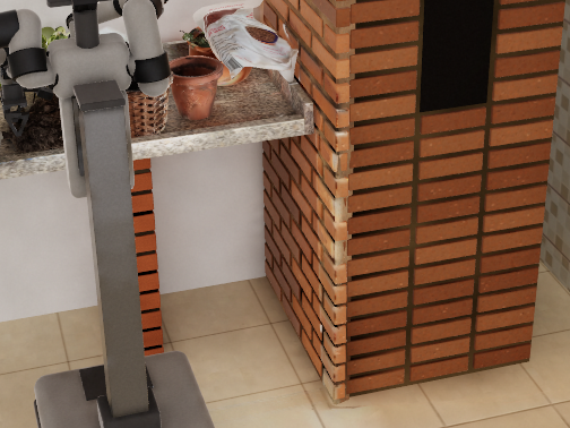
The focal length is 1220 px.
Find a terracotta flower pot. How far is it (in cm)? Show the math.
Position in the image: (206, 75)
Endpoints: (196, 55), (196, 119)
Apparent span = 119 − 55 = 64 px
True span ≈ 19.7 cm
Depth = focal length × true span / apparent span = 1220 × 19.7 / 64 = 375.5 cm
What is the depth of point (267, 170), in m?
4.186
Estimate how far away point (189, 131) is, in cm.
347.5
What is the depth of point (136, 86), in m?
3.572
